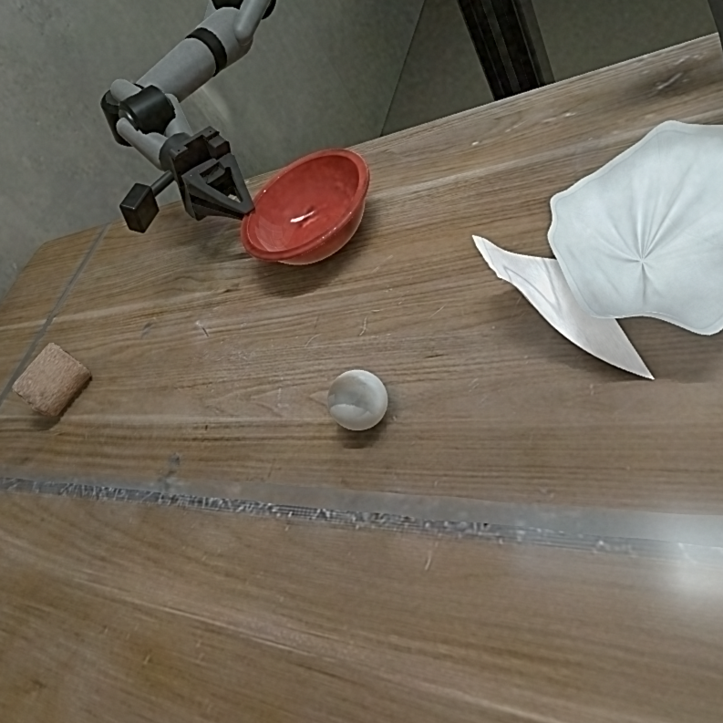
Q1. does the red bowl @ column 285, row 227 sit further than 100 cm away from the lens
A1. No

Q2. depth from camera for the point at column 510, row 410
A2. Estimated at 44.2 cm.

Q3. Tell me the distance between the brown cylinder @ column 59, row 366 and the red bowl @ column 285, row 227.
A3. About 32.5 cm.

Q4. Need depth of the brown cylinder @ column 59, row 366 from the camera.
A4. About 69.6 cm from the camera.

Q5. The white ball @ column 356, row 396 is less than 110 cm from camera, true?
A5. Yes

